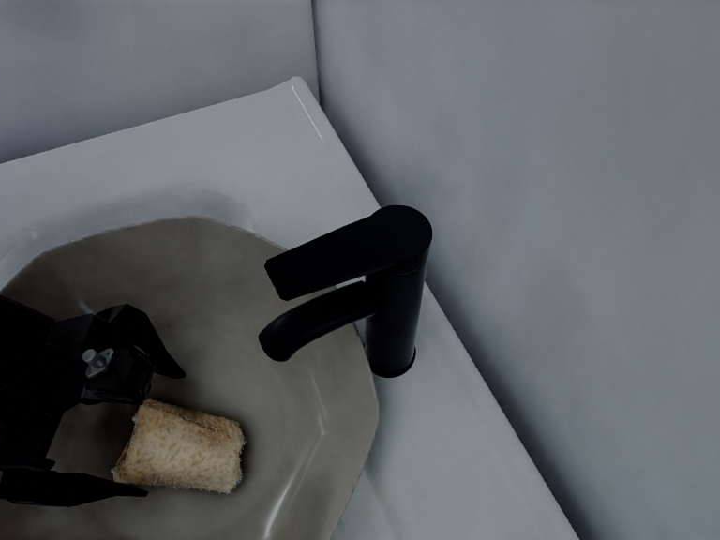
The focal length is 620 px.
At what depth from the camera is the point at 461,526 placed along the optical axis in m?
0.45

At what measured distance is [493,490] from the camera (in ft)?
1.53

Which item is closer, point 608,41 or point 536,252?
point 608,41

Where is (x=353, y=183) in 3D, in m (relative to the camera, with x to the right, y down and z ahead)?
(-0.006, -0.088, 0.628)

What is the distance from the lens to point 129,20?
25.31 inches

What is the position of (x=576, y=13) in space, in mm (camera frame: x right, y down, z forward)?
(108, -128, 302)

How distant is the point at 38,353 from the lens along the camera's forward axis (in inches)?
15.63

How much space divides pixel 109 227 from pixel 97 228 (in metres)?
0.01

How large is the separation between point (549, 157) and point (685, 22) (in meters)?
0.13

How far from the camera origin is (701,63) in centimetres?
24.1

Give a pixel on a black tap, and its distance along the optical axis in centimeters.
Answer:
(312,267), 36.9 centimeters

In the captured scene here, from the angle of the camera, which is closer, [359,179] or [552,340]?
[552,340]

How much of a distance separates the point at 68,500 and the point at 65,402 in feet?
0.20

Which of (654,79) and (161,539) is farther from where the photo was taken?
(161,539)

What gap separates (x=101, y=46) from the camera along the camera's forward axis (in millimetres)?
654

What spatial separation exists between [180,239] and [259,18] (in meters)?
0.30

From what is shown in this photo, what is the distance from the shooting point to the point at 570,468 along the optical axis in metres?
0.49

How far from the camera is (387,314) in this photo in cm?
43.4
